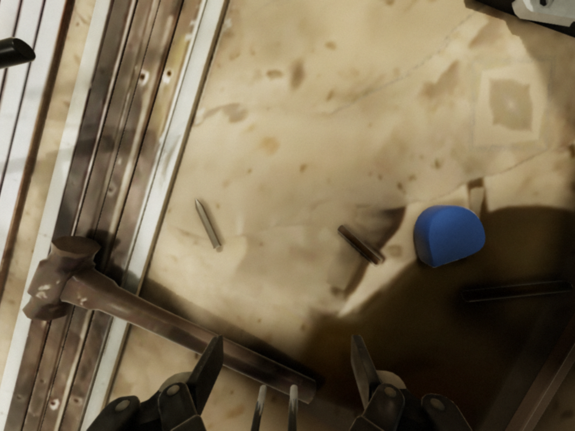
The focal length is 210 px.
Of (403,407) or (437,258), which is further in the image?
(437,258)

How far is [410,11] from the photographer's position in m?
0.226

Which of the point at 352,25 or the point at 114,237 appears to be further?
the point at 114,237

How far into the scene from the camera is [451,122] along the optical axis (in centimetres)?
23.2

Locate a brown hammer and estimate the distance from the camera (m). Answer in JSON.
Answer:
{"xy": [78, 277], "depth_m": 0.245}

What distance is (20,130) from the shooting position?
265 millimetres

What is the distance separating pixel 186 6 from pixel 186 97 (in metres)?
0.092

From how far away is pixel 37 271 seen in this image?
9.35 inches

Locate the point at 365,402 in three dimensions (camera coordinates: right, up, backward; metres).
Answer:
(0.041, -0.097, -0.108)

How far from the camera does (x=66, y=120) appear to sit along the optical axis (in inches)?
10.21

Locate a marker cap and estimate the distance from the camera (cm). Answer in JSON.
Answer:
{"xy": [20, 53], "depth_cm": 17.3}

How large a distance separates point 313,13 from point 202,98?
157 millimetres

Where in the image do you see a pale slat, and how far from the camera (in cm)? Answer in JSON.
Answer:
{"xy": [74, 110], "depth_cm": 25.7}

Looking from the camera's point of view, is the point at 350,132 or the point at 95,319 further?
the point at 95,319

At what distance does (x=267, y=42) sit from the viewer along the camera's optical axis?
0.791 feet

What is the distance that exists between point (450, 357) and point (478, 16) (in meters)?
0.401

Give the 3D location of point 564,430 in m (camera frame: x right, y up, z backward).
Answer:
(0.366, -0.283, -0.256)

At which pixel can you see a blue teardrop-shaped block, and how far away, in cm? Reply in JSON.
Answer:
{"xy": [445, 241], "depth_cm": 21.3}

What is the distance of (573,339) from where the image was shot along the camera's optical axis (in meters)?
0.231

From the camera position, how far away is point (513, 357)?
0.251m

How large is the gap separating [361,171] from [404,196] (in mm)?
60
